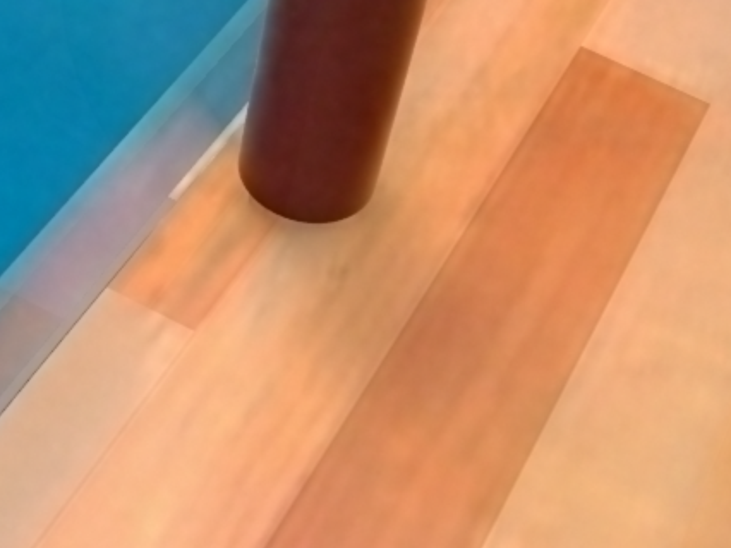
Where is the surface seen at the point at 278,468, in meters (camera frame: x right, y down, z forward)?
(-0.014, 0.032, 0.282)

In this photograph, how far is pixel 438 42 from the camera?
1.187ft

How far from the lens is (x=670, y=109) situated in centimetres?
36.2

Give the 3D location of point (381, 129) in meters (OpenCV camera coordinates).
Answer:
(0.003, -0.026, 0.307)

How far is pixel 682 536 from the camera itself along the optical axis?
288 mm

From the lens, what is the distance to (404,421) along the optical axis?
29.3 centimetres

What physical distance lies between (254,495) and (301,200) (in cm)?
6.2

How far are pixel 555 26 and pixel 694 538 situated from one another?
5.11 inches

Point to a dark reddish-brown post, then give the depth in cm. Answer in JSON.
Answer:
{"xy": [335, 110], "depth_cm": 29.7}

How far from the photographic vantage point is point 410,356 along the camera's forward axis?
0.995 ft

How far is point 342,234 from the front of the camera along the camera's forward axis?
1.049 ft

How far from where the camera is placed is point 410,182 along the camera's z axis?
0.332 meters

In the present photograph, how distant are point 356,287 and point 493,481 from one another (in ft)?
0.151

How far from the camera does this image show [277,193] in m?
0.315
